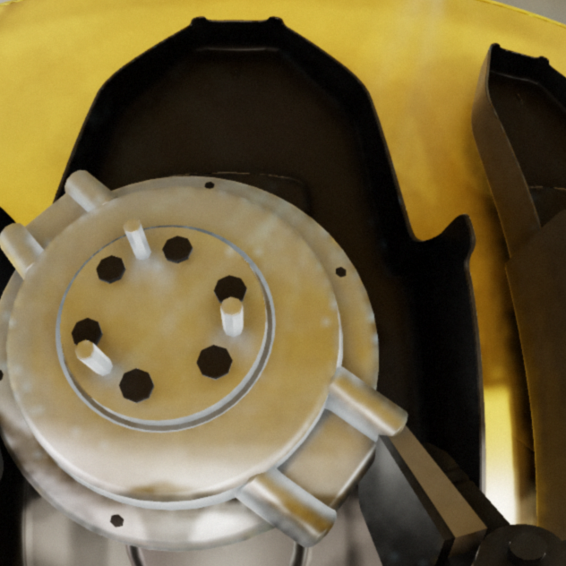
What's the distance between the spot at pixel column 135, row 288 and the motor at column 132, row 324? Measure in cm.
0.8 cm
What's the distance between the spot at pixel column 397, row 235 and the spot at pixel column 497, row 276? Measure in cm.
6.8 cm
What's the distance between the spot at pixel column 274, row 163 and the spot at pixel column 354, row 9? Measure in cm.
19.3 cm
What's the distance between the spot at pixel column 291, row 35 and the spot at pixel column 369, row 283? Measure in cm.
14.3 cm
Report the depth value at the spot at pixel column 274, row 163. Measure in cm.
17.6 cm
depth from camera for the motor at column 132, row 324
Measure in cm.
7.1 cm
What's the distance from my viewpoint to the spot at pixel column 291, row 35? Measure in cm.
18.3 cm
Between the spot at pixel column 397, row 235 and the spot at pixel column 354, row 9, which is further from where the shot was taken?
The spot at pixel column 354, row 9
